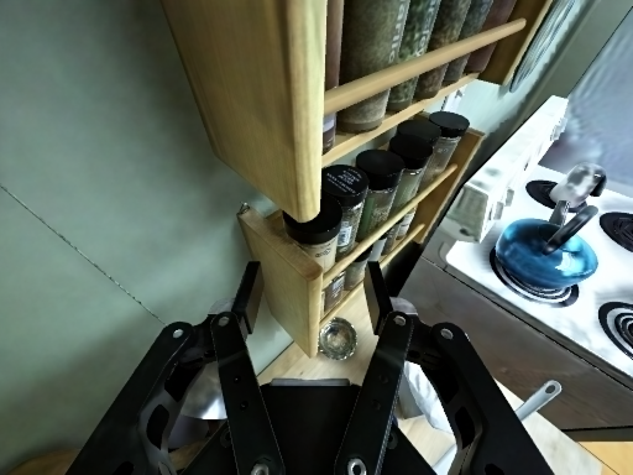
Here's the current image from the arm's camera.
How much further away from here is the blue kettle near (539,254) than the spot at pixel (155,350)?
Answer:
0.489 m
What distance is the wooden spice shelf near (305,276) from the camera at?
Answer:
0.177 m
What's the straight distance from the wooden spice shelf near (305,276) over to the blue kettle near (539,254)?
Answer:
0.690 m
